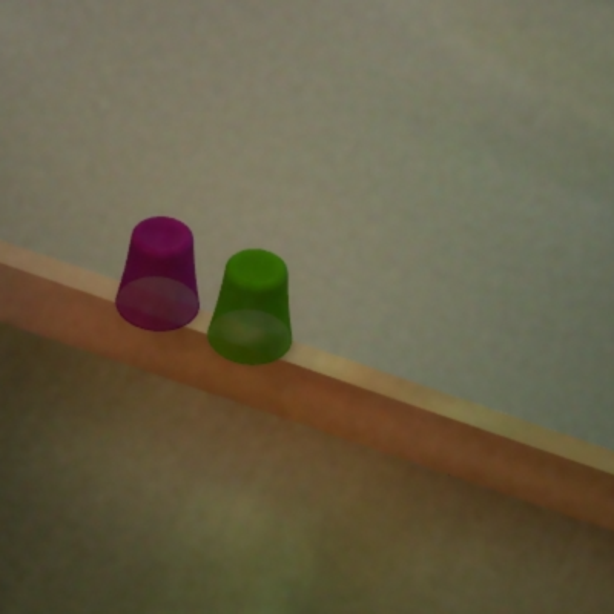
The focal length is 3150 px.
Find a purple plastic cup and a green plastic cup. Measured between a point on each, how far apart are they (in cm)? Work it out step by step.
Purple plastic cup: pixel (165, 275), depth ≈ 281.1 cm
Green plastic cup: pixel (249, 340), depth ≈ 280.5 cm
Gap across the image ≈ 9.5 cm
Depth gap = 281.1 - 280.5 = 0.6 cm
Distance = √(gap across the image² + depth gap²) = √(9.5² + 0.6²) = 9.5 cm
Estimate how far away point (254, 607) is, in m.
2.681
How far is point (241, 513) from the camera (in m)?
2.764
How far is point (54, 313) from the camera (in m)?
2.911
